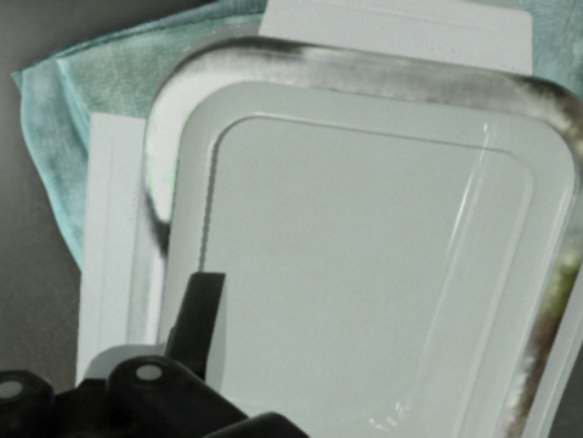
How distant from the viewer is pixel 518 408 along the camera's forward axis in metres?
0.25

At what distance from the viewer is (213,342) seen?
130 mm

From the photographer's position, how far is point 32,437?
0.10 metres

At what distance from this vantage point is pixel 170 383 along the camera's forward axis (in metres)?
0.11

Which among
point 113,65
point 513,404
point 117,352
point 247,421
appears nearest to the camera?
point 247,421

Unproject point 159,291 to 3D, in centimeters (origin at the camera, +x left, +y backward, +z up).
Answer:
(3.9, -23.1, -2.1)

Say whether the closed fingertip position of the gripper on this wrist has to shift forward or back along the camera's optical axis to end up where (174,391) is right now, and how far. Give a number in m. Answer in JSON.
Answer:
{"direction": "back", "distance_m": 0.062}

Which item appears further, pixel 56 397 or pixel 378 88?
pixel 378 88

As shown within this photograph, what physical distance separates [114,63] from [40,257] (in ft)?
0.32

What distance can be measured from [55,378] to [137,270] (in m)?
0.15

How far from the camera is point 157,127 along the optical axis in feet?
0.69

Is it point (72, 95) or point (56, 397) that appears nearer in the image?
point (56, 397)

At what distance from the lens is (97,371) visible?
12.2 cm

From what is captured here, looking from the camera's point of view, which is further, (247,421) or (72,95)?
(72,95)

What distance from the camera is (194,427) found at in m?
0.10

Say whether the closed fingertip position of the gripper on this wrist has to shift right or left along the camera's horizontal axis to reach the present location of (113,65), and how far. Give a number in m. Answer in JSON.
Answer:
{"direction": "left", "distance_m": 0.093}

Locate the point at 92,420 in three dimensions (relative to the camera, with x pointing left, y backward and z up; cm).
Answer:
(2.8, -11.0, -2.8)

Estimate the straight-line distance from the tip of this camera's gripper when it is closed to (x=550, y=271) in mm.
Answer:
78

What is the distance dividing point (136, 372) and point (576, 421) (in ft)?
1.01

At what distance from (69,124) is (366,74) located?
0.13 meters

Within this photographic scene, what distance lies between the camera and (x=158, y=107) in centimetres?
20.8

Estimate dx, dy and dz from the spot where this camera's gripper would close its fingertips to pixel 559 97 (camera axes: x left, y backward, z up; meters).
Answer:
(-0.041, -0.041, 0.049)

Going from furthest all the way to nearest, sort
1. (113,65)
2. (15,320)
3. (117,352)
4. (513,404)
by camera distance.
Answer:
1. (15,320)
2. (113,65)
3. (513,404)
4. (117,352)

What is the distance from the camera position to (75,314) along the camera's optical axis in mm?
339

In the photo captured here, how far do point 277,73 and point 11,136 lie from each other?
0.15 metres

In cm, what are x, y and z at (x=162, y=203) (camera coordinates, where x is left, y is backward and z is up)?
(3.6, -21.9, 0.4)
